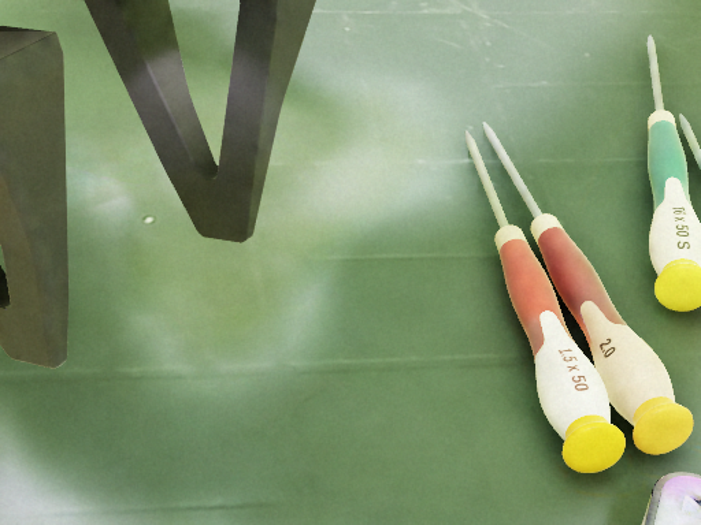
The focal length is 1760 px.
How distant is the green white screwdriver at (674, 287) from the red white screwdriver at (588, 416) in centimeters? Straight line: 6.3 cm.
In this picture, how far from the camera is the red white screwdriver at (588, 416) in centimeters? The red white screwdriver at (588, 416) sits about 39.9 cm away.
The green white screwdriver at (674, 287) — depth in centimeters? Close to 44.7 cm.
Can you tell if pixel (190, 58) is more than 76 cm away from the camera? No.
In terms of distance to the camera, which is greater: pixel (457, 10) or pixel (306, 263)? That would be pixel (457, 10).
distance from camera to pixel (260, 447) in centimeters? About 40.0 cm.
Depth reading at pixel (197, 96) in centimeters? Looks like 51.0 cm.
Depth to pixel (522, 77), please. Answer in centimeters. Depth: 53.6 cm.
